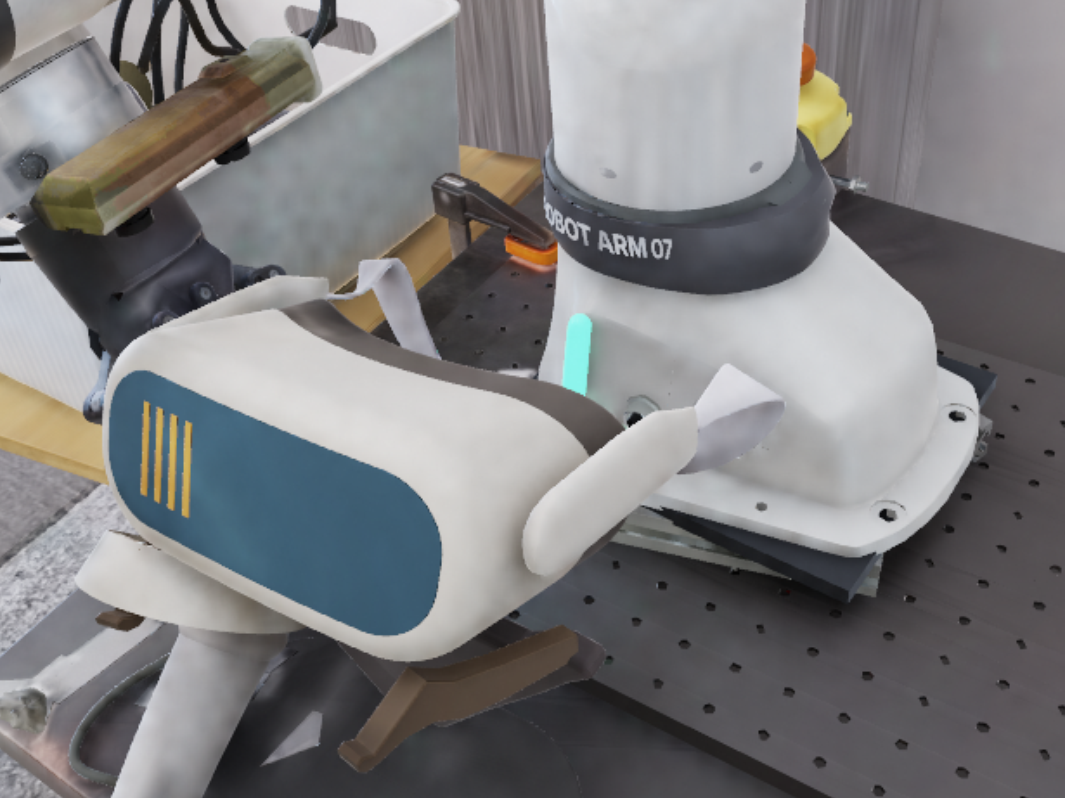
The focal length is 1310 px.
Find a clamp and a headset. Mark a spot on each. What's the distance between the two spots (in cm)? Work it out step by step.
Clamp: at (463, 199), depth ≈ 84.6 cm
Headset: at (305, 464), depth ≈ 41.1 cm
Offset across the image ≈ 14.7 cm
Depth offset = 84.6 − 41.1 = 43.5 cm
Total distance = √(offset across the image² + depth offset²) = √(14.7² + 43.5²) = 45.9 cm
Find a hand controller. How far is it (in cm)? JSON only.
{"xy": [165, 795], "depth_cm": 50.6}
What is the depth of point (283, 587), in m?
0.427
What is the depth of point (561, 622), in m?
0.605
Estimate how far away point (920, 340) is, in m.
0.604
